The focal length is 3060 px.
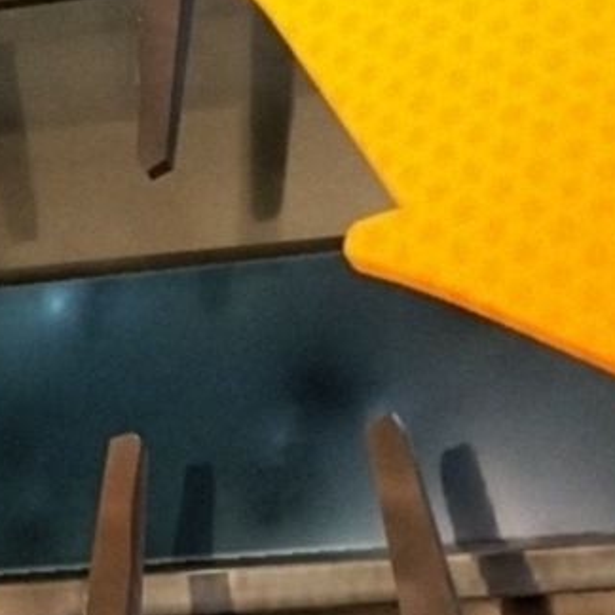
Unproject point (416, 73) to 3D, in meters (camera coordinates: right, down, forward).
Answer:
(0.016, -0.035, 0.463)

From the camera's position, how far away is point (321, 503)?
61.8 cm

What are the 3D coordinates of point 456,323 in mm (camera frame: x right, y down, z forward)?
(30, 3, 626)

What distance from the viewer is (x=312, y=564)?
0.624m

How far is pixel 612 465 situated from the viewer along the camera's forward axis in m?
0.600

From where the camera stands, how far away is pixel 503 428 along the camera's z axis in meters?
0.612

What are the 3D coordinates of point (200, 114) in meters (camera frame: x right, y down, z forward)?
(-0.025, -0.044, 0.707)

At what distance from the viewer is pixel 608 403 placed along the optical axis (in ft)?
1.990

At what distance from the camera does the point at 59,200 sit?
2.329 feet

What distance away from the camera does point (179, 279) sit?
25.73 inches

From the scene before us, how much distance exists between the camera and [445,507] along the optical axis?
0.609 metres

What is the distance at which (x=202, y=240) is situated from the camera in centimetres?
69.2
